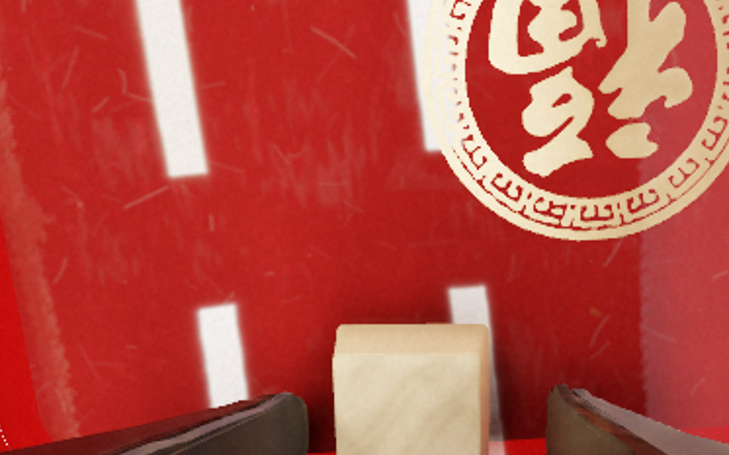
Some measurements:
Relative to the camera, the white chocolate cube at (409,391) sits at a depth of 0.095 m.
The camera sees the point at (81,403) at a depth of 0.120 m.
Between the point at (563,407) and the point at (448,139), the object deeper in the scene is the point at (448,139).
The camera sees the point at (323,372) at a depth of 0.113 m.
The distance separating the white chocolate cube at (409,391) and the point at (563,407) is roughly 0.024 m.
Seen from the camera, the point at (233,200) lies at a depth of 0.114 m.
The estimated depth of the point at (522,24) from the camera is 0.105 m.
